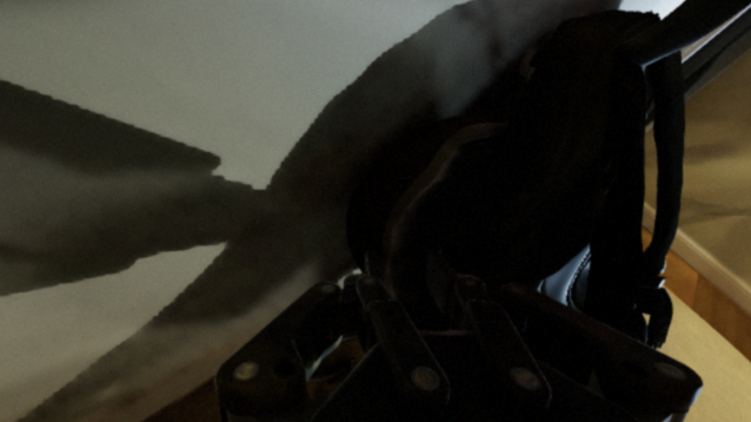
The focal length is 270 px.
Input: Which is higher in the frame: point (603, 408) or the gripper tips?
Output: The gripper tips are higher in the frame.
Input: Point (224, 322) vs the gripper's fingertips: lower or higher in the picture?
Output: Point (224, 322) is lower in the picture.
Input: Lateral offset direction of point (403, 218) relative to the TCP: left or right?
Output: Right, I think.
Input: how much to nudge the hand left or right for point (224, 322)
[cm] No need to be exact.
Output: Roughly 15 cm to the left for point (224, 322).
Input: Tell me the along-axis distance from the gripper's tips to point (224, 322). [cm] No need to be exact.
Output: 5 cm or so.
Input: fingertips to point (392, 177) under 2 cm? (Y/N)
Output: N
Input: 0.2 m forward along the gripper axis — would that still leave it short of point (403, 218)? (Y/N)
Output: N
